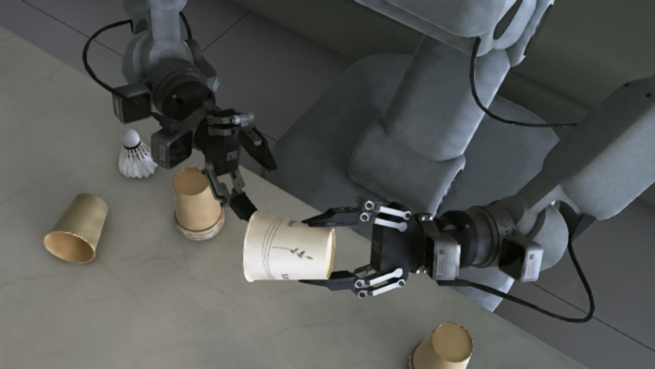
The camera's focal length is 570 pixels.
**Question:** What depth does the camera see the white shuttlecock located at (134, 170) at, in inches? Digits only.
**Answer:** 36.5

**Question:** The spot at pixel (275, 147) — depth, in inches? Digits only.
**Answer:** 48.9

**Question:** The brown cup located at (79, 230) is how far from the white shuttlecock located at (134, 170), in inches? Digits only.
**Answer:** 6.0

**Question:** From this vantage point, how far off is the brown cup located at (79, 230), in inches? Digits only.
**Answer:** 31.8

